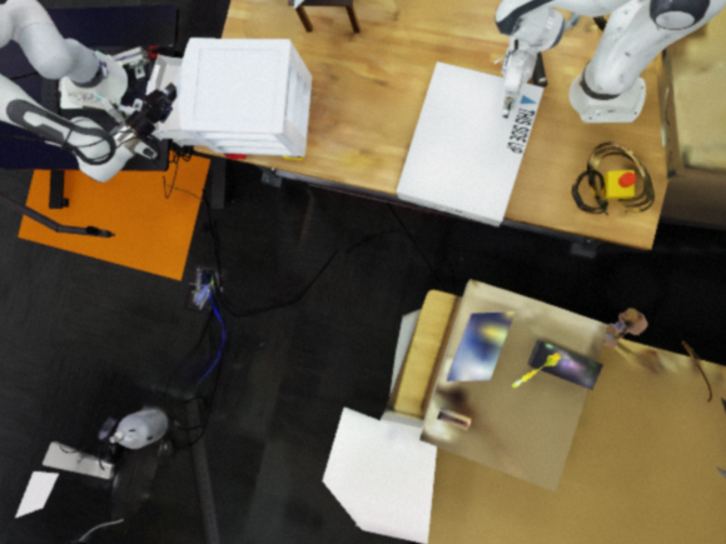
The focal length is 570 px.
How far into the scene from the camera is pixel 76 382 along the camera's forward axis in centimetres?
276.1

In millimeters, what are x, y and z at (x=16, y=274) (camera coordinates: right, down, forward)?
(-1732, 13, 2844)

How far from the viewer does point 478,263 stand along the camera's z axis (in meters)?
2.52

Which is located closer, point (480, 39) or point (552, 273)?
point (480, 39)

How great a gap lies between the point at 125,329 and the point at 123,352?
109 mm

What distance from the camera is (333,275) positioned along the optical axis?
8.554 feet

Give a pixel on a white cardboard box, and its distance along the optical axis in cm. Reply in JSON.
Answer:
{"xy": [463, 121], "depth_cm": 173.2}

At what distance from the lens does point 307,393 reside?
259.1 cm

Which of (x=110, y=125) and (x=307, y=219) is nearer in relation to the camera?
(x=110, y=125)

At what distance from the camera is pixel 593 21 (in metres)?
1.80

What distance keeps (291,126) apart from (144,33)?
781 millimetres

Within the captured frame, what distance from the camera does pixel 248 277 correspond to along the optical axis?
266.6 cm

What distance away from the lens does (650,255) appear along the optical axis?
2.41m

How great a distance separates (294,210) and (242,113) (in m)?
1.03

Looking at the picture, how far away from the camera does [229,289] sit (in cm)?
267.6

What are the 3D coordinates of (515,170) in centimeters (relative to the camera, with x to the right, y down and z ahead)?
(45.3, -30.2, 170.1)

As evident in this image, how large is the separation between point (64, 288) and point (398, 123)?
192.5cm

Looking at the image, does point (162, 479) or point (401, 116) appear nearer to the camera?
point (401, 116)
